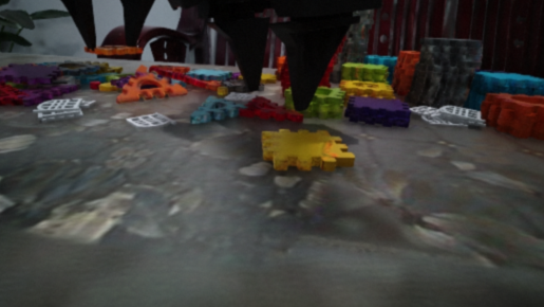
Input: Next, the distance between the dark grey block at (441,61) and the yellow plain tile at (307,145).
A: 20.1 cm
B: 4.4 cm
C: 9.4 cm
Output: A
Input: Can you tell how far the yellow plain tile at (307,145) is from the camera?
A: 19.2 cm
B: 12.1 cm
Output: A
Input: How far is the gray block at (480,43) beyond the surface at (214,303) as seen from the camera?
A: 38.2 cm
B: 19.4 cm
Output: B
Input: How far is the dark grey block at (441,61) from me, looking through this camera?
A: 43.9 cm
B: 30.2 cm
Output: B
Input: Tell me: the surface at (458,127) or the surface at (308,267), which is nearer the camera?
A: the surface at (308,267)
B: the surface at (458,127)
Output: A
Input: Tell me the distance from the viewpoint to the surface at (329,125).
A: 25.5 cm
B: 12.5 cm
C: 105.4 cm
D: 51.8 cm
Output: A
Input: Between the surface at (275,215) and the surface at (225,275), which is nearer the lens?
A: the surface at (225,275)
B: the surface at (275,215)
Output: A
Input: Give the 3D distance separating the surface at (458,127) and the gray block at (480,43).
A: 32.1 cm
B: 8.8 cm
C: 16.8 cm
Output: B
